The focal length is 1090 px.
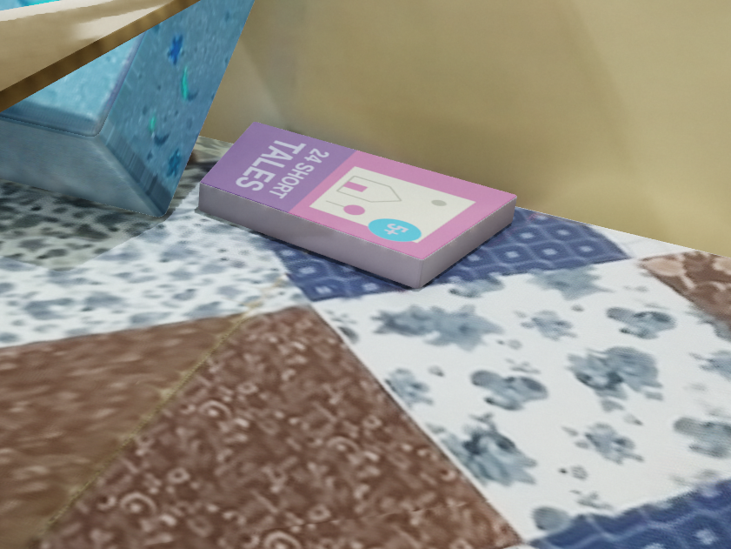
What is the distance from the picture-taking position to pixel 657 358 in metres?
0.553

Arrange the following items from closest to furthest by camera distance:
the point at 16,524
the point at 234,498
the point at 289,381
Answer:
the point at 16,524 → the point at 234,498 → the point at 289,381

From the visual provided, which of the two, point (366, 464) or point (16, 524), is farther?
point (366, 464)

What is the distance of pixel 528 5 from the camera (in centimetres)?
71.6

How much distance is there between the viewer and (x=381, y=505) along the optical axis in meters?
0.421

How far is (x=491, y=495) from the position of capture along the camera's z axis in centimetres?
43.5

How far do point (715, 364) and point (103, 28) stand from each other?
445 mm

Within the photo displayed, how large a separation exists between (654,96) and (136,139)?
0.343 meters

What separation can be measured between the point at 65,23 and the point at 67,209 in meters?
0.452

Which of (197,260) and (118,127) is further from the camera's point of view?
(197,260)

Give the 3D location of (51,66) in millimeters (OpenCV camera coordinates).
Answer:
(-44, -29, 153)

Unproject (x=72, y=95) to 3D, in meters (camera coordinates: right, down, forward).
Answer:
(-0.146, -0.089, 0.547)

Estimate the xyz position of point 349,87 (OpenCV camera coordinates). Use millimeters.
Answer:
(-11, -133, 777)

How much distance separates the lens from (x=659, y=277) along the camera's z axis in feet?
2.109

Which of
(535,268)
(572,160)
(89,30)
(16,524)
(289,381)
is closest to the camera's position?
(89,30)

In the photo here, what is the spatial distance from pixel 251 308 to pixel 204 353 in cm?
5.1

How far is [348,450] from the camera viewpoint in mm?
451

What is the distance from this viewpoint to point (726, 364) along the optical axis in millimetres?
556

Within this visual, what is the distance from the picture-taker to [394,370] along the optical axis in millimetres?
513

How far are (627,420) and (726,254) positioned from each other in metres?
0.284

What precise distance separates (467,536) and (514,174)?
397mm

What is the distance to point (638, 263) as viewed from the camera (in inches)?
25.94
